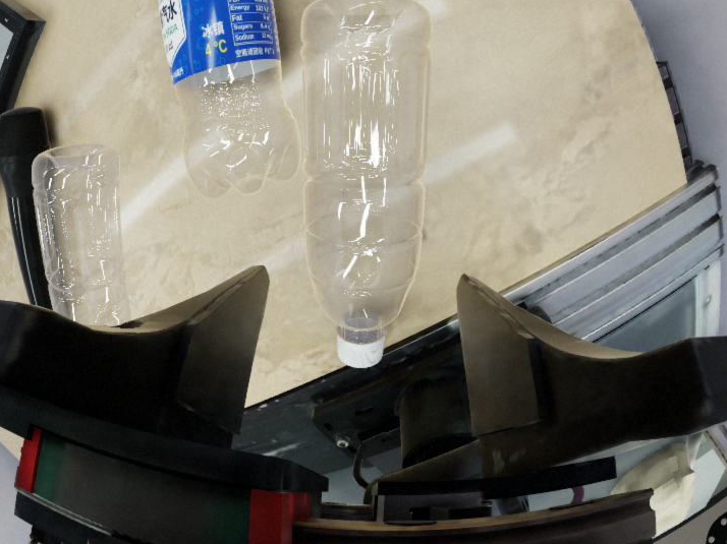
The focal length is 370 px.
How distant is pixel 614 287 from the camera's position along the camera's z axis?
25.5 cm

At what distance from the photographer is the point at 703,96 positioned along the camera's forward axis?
0.584ft

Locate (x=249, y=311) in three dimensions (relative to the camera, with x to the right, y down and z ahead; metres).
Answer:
(-0.041, 0.014, 0.128)

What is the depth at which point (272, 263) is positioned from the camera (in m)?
0.249

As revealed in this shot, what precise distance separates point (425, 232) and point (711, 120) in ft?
0.850

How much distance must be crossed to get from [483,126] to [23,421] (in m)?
0.236

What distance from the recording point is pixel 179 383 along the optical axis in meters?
0.075

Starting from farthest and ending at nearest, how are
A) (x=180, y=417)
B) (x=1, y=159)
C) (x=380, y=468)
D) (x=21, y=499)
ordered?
(x=380, y=468) > (x=1, y=159) > (x=180, y=417) > (x=21, y=499)

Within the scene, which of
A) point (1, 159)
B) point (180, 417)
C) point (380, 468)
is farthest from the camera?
point (380, 468)

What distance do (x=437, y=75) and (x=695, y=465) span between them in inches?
33.63

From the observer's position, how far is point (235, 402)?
0.114 meters

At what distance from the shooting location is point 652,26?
0.188 m

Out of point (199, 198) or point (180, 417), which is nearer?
point (180, 417)

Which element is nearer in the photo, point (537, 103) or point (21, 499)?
point (21, 499)

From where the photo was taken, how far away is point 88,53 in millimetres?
178

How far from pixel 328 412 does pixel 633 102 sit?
32.3cm

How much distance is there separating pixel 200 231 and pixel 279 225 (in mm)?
58

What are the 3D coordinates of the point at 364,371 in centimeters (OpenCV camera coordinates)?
(0.1, 7.9, 28.5)

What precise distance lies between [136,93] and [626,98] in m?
0.330

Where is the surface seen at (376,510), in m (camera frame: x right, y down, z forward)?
(0.004, 0.066, 0.088)

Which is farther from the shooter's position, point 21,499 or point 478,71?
point 478,71

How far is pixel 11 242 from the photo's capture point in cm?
24.2

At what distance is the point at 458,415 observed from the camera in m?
0.213
